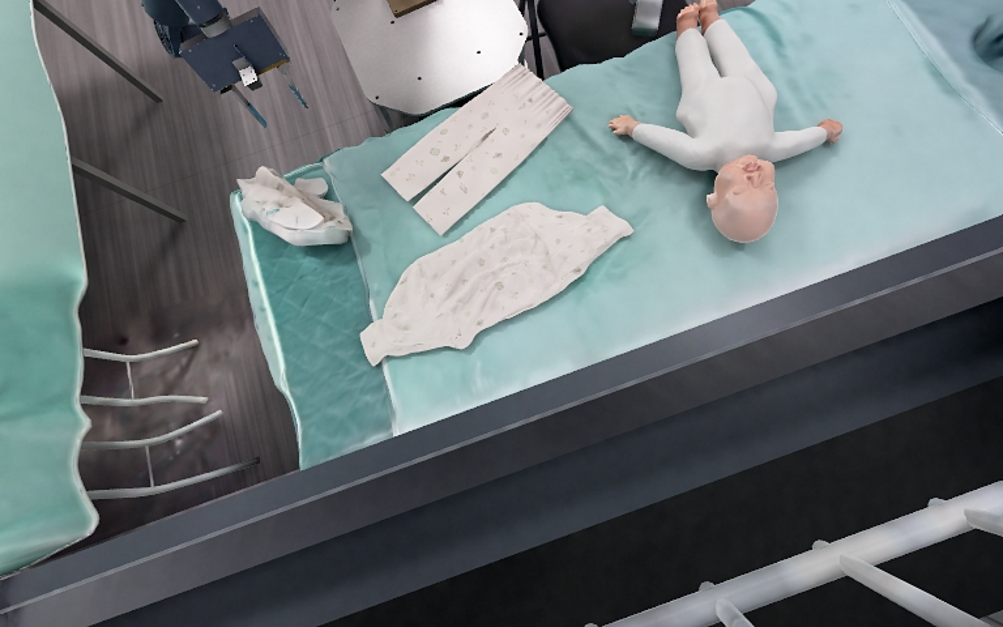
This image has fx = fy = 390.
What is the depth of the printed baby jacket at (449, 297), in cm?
75.4
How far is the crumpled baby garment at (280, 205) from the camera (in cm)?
72.9
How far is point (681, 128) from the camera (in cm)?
78.4
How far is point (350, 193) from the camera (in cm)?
80.6
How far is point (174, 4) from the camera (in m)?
0.702
